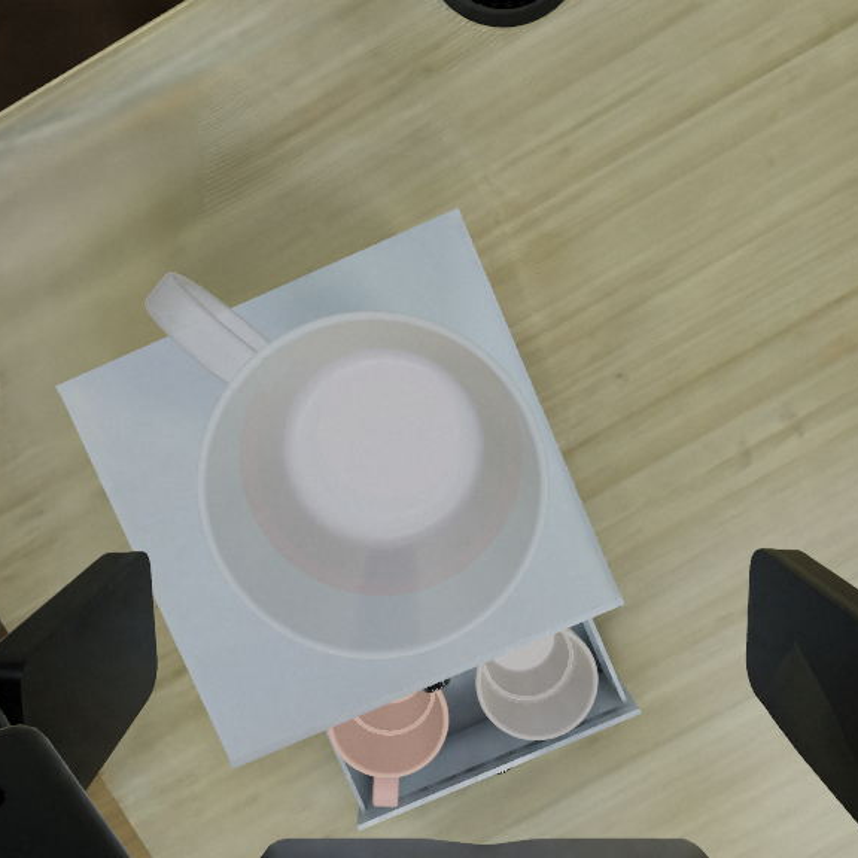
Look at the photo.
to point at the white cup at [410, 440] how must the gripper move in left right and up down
0.2 inches to the left, 0.2 inches up

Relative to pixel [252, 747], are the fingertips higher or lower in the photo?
Higher

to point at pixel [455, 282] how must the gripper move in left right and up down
0.4 inches to the right, 2.0 inches up

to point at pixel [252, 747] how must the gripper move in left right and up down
2.6 inches to the left, 5.0 inches down

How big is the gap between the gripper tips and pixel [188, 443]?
About 7.3 inches

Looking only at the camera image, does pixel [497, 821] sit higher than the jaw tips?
No

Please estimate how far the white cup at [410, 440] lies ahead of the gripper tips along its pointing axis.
About 4.2 inches

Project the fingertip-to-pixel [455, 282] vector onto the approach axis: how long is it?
About 6.6 inches

